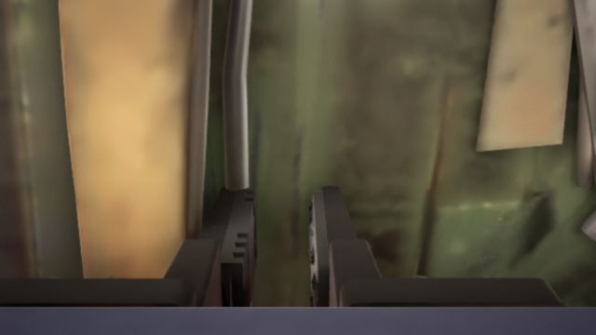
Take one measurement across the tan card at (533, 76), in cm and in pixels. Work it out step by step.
True size ≈ 1.7 cm
Opposite edges: (487, 72), (567, 80)
Size in pixels = √((567 - 487)² + (80 - 72)²) = 80 px
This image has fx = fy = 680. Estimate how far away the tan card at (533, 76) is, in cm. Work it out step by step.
Depth = focal length × true size / size in pixels = 680 × 1.7 / 80 = 14.4 cm
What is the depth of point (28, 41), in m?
0.119
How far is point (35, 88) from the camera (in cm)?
12.2
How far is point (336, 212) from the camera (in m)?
0.133
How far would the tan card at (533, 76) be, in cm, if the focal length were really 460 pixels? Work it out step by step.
Depth = focal length × true size / size in pixels = 460 × 1.7 / 80 = 9.8 cm
